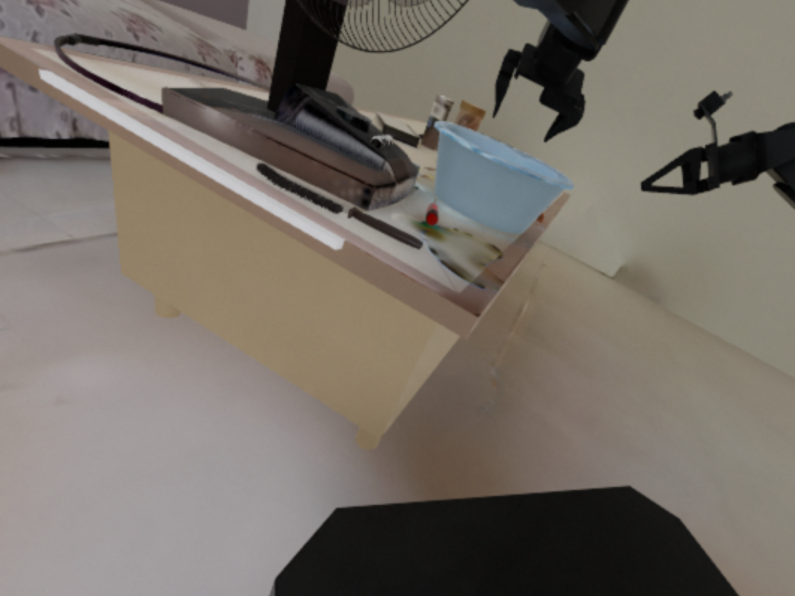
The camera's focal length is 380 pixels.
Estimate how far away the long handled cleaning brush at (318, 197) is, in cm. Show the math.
Actual span: about 22.1 cm
Edges: (257, 167), (420, 247)
Span in the image = sqrt((420 - 257)^2 + (247 - 167)^2) = 182 px
Depth = focal length * actual span / span in the image = 380 * 22.1 / 182 = 46.1 cm
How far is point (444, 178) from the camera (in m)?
0.68
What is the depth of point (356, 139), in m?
0.54
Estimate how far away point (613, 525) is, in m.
0.54
